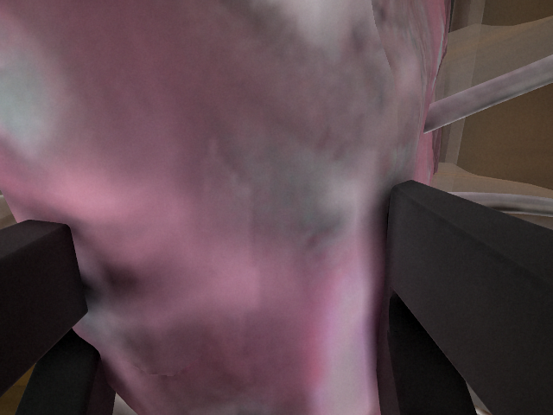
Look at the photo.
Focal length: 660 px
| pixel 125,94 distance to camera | 5.2 centimetres |
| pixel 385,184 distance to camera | 6.3 centimetres |
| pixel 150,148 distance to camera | 5.4 centimetres |
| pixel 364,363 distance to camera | 7.1 centimetres |
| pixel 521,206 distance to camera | 8.5 centimetres |
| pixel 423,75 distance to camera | 6.8 centimetres |
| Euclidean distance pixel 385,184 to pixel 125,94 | 2.6 centimetres |
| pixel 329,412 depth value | 7.1 centimetres |
